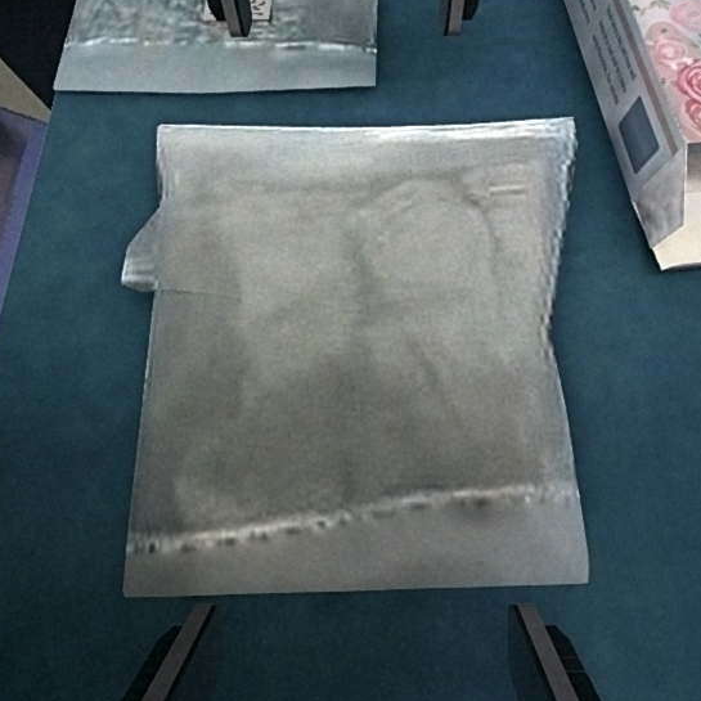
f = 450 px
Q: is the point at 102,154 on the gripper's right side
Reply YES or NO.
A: NO
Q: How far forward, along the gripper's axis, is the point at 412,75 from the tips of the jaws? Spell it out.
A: one hundred twenty-four millimetres
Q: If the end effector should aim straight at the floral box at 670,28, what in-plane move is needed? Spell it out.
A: one hundred thirty-seven millimetres to the right / two hundred eighteen millimetres up
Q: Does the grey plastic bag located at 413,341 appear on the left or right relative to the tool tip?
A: right
